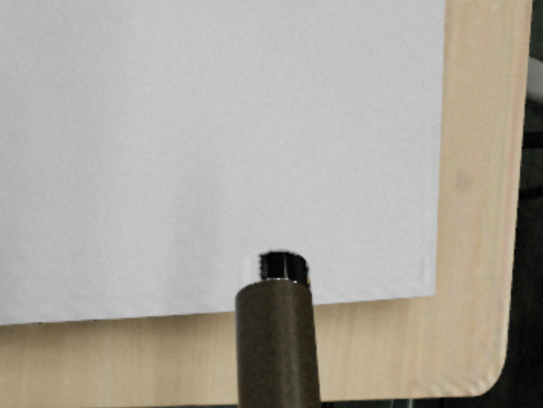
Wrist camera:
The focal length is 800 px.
closest between the point at (505,152) and the point at (40,205)	the point at (40,205)
range to the point at (331,97)	33.4 centimeters
the point at (325,205) z-depth	33.0 centimeters
the point at (248,320) camera depth	18.1 centimeters
camera range to the point at (77,314)	26.0 centimeters
